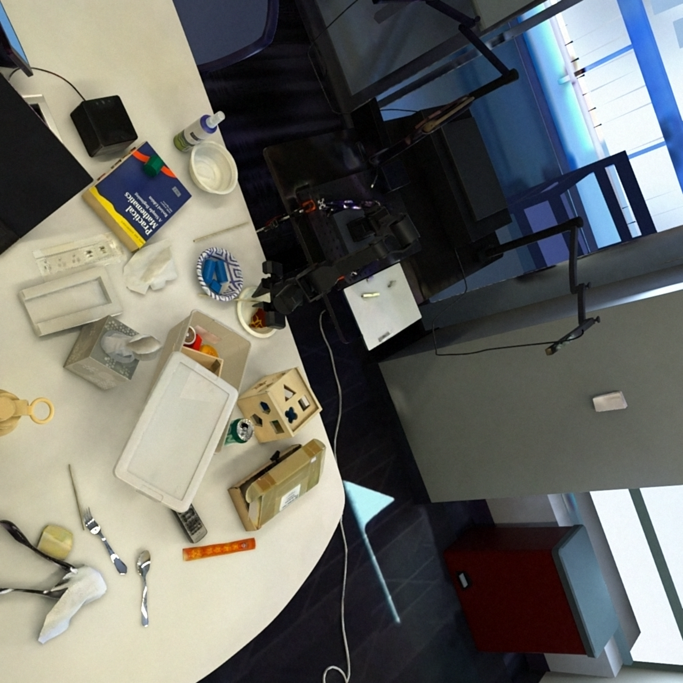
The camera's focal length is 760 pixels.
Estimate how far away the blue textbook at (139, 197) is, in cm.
183.6
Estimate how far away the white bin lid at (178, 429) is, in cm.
180.4
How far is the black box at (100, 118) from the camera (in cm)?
180.8
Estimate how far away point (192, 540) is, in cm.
185.1
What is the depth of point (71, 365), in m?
1.712
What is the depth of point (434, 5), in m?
2.216
